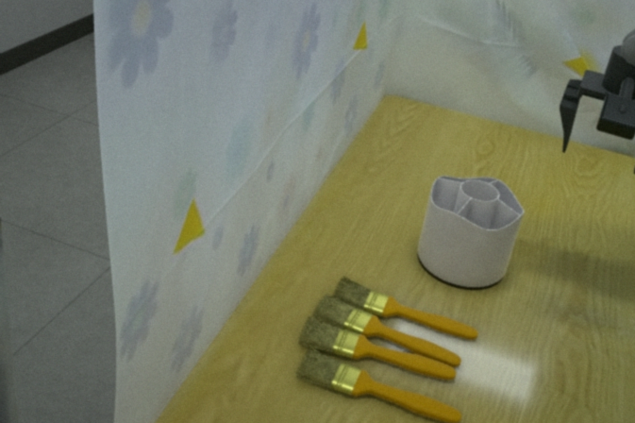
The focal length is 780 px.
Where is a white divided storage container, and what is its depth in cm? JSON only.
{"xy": [487, 224], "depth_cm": 101.3}
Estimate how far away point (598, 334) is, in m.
0.979
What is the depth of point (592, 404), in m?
0.872
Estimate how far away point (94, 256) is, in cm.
210.5
